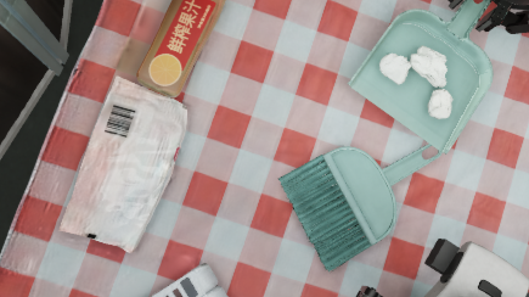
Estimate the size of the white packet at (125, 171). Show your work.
True size ≈ 17.4 cm
Edges: (100, 242), (154, 91)
Apparent size = sqrt((154 - 100)^2 + (242 - 91)^2) = 160 px
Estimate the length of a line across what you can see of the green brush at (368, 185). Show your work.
True size ≈ 10.9 cm
Edges: (347, 146), (392, 227)
Apparent size = sqrt((392 - 347)^2 + (227 - 146)^2) = 93 px
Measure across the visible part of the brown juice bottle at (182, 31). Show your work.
True size ≈ 5.4 cm
Edges: (161, 21), (205, 43)
Apparent size = sqrt((205 - 161)^2 + (43 - 21)^2) = 49 px
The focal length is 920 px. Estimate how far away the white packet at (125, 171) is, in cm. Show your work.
Distance = focal length * true size / apparent size = 920 * 17.4 / 160 = 100.0 cm
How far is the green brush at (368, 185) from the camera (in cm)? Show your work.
Distance = focal length * true size / apparent size = 920 * 10.9 / 93 = 107.8 cm
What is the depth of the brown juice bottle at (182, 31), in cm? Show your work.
Distance = focal length * true size / apparent size = 920 * 5.4 / 49 = 101.4 cm
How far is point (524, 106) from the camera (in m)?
1.138
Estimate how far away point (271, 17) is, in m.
1.093
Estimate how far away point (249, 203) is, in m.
1.053
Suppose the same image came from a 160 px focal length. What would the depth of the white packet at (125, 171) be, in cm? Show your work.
Distance = focal length * true size / apparent size = 160 * 17.4 / 160 = 17.4 cm
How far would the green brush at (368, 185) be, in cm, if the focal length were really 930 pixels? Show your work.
Distance = focal length * true size / apparent size = 930 * 10.9 / 93 = 109.0 cm
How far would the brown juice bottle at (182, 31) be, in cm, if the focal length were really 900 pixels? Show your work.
Distance = focal length * true size / apparent size = 900 * 5.4 / 49 = 99.2 cm
